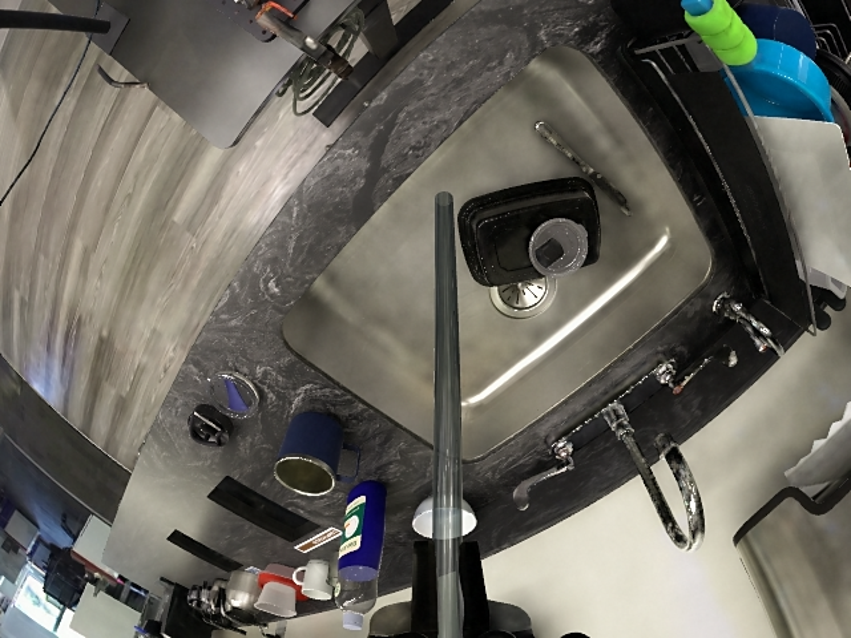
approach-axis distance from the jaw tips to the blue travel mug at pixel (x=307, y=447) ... 33.4 centimetres.
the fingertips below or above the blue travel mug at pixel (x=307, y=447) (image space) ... Below.
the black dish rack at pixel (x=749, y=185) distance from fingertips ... 41.5 centimetres.
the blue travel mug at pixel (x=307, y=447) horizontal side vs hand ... Left.
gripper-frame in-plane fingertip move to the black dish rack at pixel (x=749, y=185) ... Right by 31.8 centimetres; up by 17.7 centimetres.
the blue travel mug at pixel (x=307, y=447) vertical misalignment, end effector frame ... Down by 17.1 centimetres.
